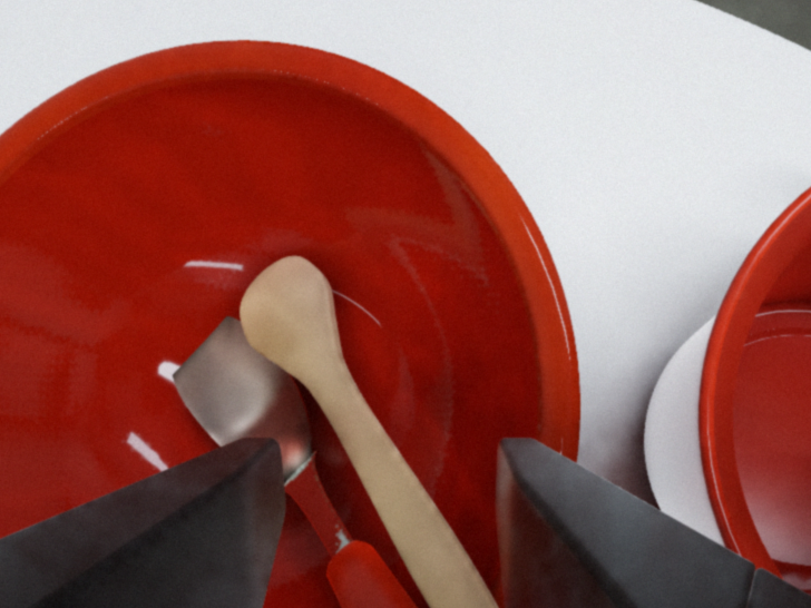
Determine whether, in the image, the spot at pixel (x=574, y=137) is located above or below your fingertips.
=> The spot at pixel (x=574, y=137) appears above the fingertips in the image.
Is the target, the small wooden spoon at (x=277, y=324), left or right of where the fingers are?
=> Confirmed: left.
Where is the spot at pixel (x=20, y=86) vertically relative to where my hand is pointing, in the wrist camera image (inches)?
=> Approximately 2.5 in up.
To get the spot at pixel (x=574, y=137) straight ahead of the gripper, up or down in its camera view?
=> Up in the wrist-cam view.
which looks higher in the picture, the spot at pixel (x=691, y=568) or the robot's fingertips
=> In the picture, the robot's fingertips appear higher than the spot at pixel (x=691, y=568).
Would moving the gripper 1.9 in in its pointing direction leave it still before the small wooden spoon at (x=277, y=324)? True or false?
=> true
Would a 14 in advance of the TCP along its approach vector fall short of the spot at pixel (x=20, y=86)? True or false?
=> false
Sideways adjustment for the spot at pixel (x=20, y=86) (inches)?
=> Just about 5.6 in left.
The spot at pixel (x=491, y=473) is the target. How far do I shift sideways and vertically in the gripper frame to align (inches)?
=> The gripper should go 0.7 in right and 1.1 in down.
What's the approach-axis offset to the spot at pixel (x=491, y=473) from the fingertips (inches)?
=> Close to 2.0 in.
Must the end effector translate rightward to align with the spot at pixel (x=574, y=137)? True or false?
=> true
